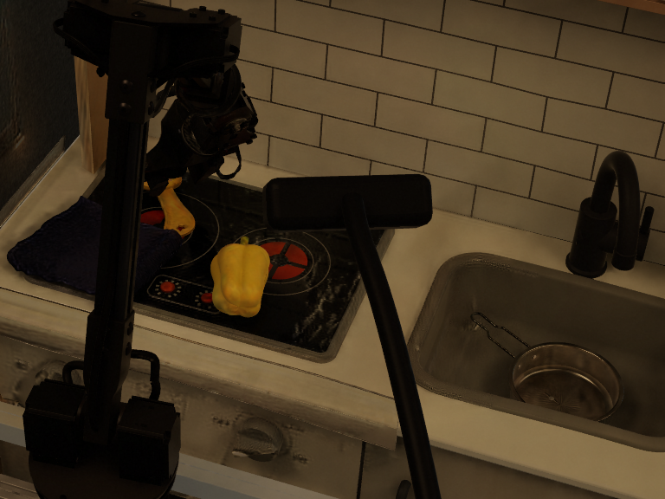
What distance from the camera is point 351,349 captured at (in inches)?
48.26

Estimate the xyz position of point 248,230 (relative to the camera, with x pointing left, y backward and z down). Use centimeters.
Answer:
(7.5, -132.7, -1.7)

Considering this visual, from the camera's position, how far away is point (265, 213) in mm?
783

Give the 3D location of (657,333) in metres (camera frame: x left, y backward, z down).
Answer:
(-0.284, -1.298, 0.073)

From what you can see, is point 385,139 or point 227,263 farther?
point 385,139

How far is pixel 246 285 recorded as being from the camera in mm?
1218

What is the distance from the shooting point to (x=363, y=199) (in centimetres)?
78.4

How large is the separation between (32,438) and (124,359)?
8.6 cm

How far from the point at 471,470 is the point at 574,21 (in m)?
0.37

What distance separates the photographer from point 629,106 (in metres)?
1.24

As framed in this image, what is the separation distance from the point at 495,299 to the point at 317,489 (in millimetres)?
238

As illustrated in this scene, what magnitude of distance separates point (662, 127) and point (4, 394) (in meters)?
0.61

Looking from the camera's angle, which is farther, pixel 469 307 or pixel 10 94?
pixel 10 94

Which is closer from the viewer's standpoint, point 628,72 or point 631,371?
point 628,72

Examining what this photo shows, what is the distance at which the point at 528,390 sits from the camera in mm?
1295

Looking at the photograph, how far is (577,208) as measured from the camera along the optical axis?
4.346 feet

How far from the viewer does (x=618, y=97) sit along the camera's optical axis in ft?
4.08
